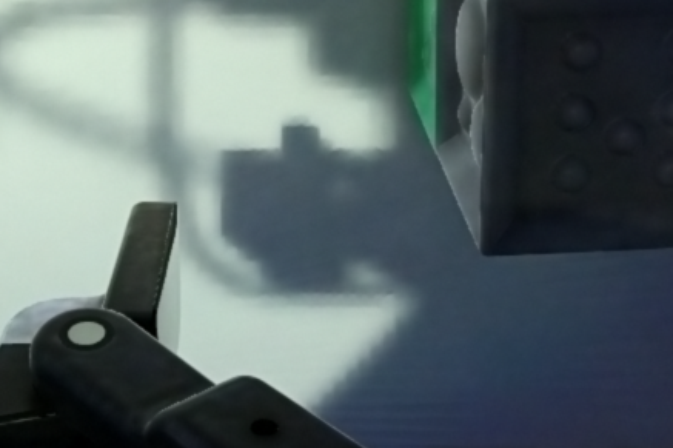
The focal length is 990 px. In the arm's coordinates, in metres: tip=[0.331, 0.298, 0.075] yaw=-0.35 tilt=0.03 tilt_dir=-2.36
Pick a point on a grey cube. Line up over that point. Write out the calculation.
Grey cube: pixel (578, 102)
Where the gripper would land: (361, 36)
Error right in the image: about 0.030 m
Error up in the image: about 0.017 m, ignoring height (the point only appears below the landing spot because of the viewpoint)
Image right, in the arm's axes = (cos(yaw), sin(yaw)) = (cos(-0.35), sin(-0.35)) = (0.939, -0.343)
Image up, in the arm's axes = (-sin(yaw), cos(yaw)) = (0.343, 0.939)
Move = error right * image right + error up * image up = 0.030 * (0.939, -0.343) + 0.017 * (0.343, 0.939) = (0.034, 0.006) m
Target = tip + move = (0.331, 0.298) + (0.034, 0.006) = (0.365, 0.304) m
Length of the move = sqrt(0.034^2 + 0.006^2) = 0.035 m
Already lined up (within 0.02 m)? 0.035 >= 0.02, so no
